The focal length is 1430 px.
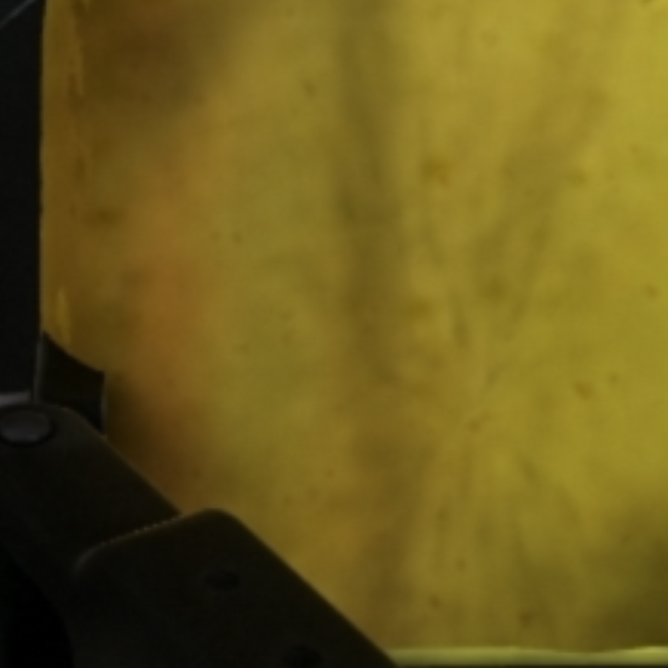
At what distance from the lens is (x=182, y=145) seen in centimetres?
12.8

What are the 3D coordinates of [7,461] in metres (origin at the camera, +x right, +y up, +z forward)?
(-0.026, -0.010, 0.114)

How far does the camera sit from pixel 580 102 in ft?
0.422

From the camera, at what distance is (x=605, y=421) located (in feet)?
0.431

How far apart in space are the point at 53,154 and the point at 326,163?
1.09 inches

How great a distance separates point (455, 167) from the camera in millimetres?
129

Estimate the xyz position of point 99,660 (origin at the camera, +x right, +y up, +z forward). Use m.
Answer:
(-0.016, -0.023, 0.101)

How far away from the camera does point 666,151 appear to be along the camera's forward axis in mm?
130

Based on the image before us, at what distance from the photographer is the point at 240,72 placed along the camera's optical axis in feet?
0.417

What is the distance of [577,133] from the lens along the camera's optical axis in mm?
129

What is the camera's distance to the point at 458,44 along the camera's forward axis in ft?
0.419

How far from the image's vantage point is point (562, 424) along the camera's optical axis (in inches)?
5.16

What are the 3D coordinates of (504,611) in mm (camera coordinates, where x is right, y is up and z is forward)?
(15, -25, 132)
